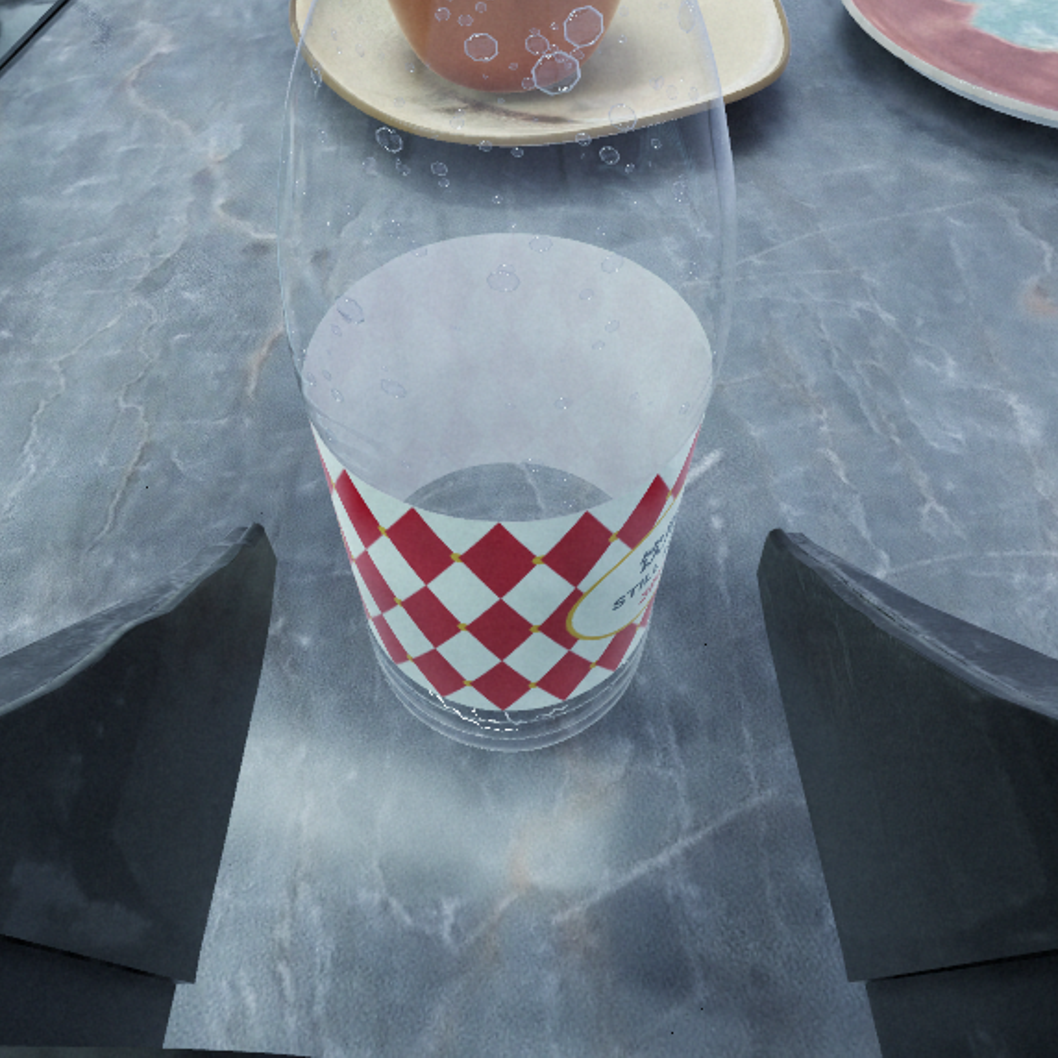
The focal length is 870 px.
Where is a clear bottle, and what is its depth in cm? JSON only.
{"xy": [511, 600], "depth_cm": 12.8}
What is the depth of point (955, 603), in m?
0.236
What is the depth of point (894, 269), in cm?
31.3
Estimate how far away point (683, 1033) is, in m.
0.180
